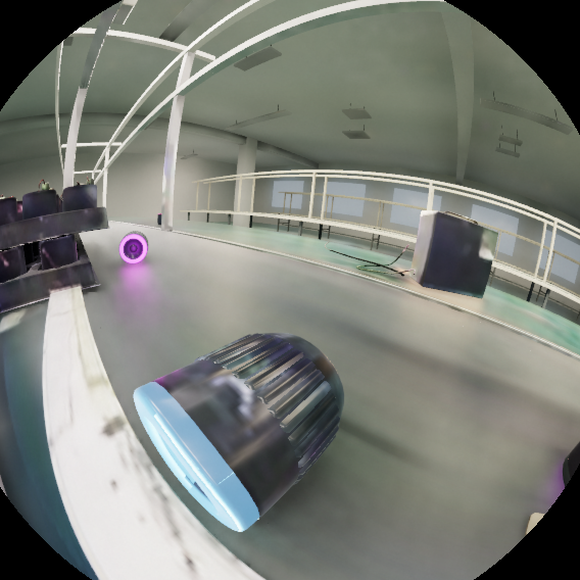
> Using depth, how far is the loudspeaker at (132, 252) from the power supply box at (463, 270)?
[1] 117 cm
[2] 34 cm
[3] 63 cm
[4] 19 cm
[3]
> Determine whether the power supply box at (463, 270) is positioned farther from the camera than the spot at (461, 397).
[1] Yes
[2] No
[1]
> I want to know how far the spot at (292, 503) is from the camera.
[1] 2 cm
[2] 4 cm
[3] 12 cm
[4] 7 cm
[4]
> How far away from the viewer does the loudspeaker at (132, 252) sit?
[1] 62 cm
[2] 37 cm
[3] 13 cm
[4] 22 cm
[2]
